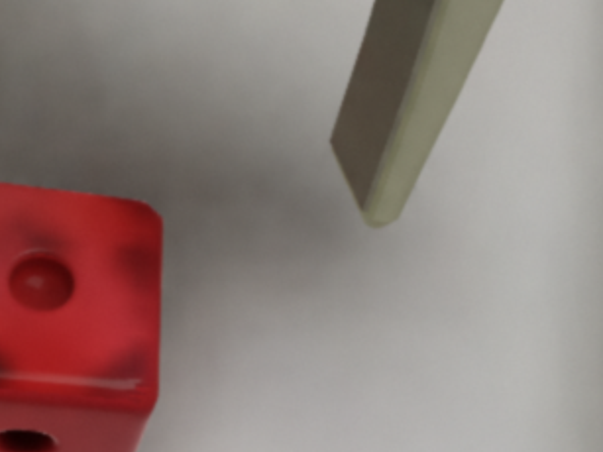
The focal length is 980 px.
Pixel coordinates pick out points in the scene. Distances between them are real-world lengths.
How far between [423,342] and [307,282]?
2.5 centimetres

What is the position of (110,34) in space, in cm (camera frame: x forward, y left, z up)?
(21.2, 4.1, 4.1)

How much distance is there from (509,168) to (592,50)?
0.164 feet

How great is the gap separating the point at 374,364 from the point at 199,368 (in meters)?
0.034

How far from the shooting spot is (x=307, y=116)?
0.215 metres

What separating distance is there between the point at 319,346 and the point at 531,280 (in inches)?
2.01

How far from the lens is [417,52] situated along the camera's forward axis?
3.73 inches

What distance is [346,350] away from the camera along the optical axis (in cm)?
18.5

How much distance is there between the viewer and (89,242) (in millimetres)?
141

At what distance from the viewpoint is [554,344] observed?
20.0cm

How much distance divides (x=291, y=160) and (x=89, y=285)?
79mm

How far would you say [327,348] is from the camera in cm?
18.4

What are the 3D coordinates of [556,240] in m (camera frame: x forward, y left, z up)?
(0.215, -0.054, -0.003)

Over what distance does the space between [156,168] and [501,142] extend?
80 mm

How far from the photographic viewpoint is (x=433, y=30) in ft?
0.307

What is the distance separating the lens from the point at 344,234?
7.87 inches

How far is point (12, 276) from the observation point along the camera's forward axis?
0.136 metres

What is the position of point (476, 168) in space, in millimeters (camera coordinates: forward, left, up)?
(221, -38, 12)
